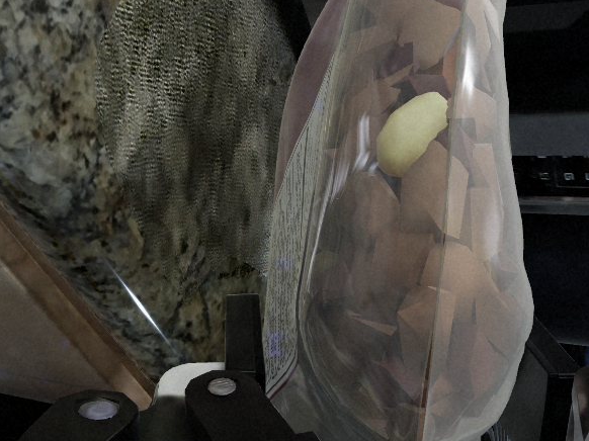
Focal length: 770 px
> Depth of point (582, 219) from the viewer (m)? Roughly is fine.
0.60
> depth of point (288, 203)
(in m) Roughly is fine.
0.21
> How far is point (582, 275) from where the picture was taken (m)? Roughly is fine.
0.60
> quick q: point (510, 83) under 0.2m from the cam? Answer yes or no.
no
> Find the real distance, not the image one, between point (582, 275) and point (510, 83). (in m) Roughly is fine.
0.29
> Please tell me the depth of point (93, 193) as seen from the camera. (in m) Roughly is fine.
0.30
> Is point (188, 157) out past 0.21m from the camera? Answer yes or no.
yes
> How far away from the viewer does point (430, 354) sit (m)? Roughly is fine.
0.13
